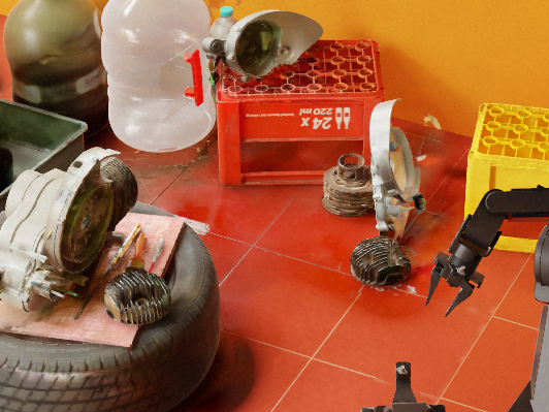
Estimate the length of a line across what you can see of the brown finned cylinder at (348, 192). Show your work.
Real size ≈ 15.5 cm
Edges: (348, 154), (348, 217)
Size in the image = 217 - 154 = 63 px
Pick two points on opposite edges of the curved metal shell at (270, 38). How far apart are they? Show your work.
Real size ≈ 28.0 cm
Edges: (213, 64), (313, 19)
Size in the image = √((313 - 213)² + (64 - 19)²) = 110 px
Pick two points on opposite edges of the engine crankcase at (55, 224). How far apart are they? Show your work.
Real size ≈ 36.2 cm
Edges: (7, 303), (102, 148)
Size in the image = √((102 - 7)² + (303 - 148)²) = 182 px
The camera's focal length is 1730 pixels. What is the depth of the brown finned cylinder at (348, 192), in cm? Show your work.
Depth = focal length × real size / size in the image = 1730 × 15.5 / 63 = 425.6 cm
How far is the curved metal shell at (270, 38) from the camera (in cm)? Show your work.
Depth = focal length × real size / size in the image = 1730 × 28.0 / 110 = 440.4 cm
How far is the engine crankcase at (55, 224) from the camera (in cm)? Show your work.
Depth = focal length × real size / size in the image = 1730 × 36.2 / 182 = 344.1 cm
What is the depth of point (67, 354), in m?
3.423
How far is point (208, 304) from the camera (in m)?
3.606
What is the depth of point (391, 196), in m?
4.054
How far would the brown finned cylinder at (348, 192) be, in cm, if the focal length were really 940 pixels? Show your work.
Depth = focal length × real size / size in the image = 940 × 15.5 / 63 = 231.3 cm
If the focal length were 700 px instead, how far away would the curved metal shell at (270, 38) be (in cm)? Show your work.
Depth = focal length × real size / size in the image = 700 × 28.0 / 110 = 178.2 cm
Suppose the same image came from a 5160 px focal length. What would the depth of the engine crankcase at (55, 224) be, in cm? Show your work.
Depth = focal length × real size / size in the image = 5160 × 36.2 / 182 = 1026.3 cm
